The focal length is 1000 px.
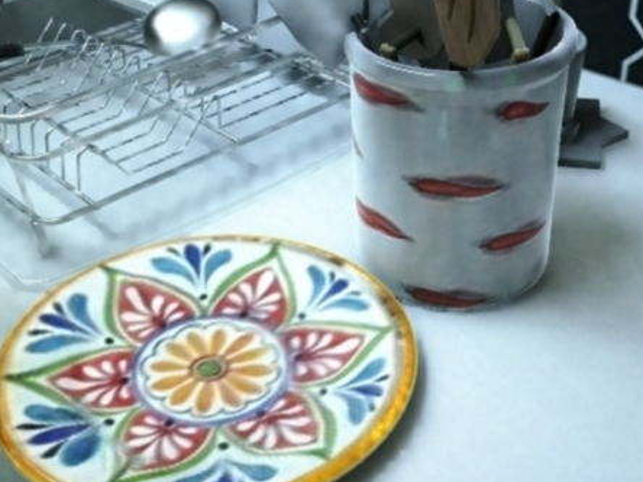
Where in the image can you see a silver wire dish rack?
[125, 80]

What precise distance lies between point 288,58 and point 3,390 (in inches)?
13.99

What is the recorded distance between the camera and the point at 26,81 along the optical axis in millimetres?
996

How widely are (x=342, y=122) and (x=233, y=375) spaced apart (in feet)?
1.12

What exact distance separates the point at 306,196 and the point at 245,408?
24.6 centimetres

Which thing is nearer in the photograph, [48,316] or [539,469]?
[539,469]

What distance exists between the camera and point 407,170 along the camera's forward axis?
0.62m

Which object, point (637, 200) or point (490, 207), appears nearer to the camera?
point (490, 207)

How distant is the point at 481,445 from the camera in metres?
0.57

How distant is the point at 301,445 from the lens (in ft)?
1.83

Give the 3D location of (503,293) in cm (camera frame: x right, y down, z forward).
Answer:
(12.1, 3.5, 66.5)

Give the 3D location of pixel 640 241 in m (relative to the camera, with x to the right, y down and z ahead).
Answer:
(0.231, 0.000, 0.726)

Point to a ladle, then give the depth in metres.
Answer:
(173, 25), 0.946 metres

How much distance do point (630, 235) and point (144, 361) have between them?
0.36m

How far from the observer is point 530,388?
1.982ft

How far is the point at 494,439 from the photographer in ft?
1.87

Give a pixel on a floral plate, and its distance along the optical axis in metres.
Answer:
(181, 374), 0.622 metres

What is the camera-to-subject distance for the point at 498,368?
2.034 feet

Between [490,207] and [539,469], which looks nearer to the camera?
[539,469]

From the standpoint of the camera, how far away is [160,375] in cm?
62.2
